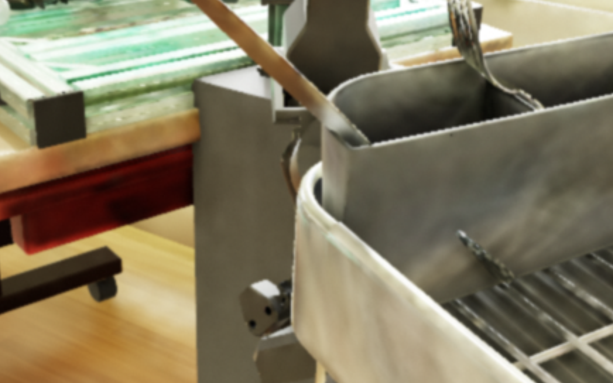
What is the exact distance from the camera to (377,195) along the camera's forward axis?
353 millimetres

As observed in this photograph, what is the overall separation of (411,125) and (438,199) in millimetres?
46

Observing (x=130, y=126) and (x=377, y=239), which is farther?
(x=130, y=126)

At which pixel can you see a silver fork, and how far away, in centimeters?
[466,40], 38.2 centimeters

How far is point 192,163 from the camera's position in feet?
2.615

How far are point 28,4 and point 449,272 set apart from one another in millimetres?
596

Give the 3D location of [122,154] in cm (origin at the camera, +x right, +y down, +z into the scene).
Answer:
(-14.9, -3.0, 73.8)

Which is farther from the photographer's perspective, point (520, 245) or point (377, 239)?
point (520, 245)

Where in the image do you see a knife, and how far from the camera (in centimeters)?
(229, 27), 29.3 centimeters

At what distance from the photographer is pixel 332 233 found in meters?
0.340

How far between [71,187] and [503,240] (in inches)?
16.48

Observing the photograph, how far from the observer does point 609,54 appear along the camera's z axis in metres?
0.455

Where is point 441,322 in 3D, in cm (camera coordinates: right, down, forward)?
(4.3, 4.2, 29.0)

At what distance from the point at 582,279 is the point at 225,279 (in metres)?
0.430

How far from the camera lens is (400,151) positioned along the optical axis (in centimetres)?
34.4

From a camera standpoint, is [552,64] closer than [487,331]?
No

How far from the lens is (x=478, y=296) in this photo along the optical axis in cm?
44.0

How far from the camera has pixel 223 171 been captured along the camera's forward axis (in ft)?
2.567

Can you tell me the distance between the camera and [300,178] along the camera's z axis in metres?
0.506
